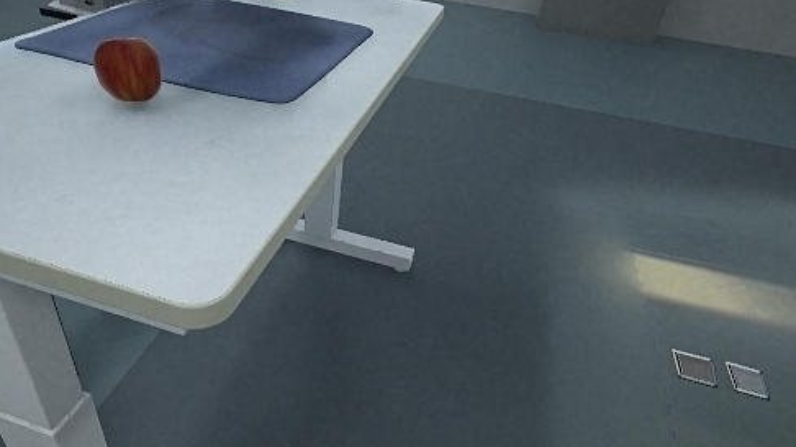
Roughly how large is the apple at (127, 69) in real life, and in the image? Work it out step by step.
Actual size: about 6.8 cm
Endpoints: (127, 39), (127, 101)
Apparent size = 101 - 39 = 62 px
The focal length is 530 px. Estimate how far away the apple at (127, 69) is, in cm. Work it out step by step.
Depth = focal length * actual size / apparent size = 530 * 6.8 / 62 = 58.1 cm
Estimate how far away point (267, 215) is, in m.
0.489
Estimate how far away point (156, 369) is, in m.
1.268
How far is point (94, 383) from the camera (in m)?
1.218
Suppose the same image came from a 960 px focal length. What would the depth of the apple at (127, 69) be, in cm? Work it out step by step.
Depth = focal length * actual size / apparent size = 960 * 6.8 / 62 = 105.3 cm
